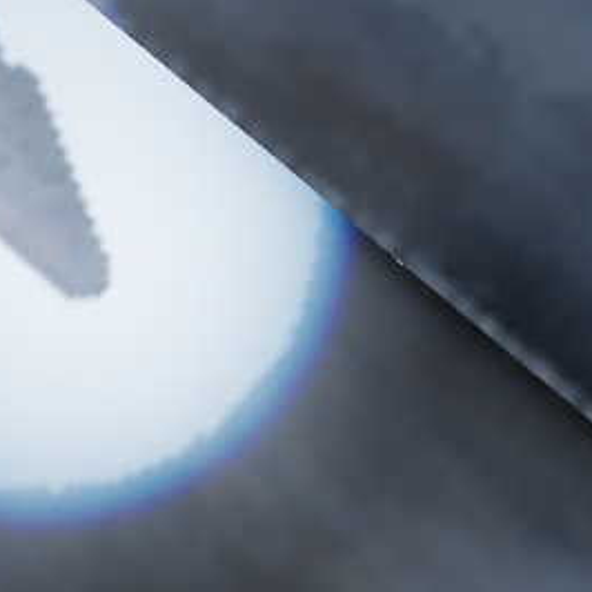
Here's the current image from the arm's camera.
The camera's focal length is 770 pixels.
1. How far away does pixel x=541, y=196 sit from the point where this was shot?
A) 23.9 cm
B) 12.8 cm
B
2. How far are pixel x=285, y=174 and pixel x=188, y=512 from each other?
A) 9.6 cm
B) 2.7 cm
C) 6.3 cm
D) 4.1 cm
A
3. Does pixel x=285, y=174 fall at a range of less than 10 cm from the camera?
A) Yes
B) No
B
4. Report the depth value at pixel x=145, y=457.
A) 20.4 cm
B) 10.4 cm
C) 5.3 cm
A
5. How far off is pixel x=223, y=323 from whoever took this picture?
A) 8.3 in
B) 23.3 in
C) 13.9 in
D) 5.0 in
A
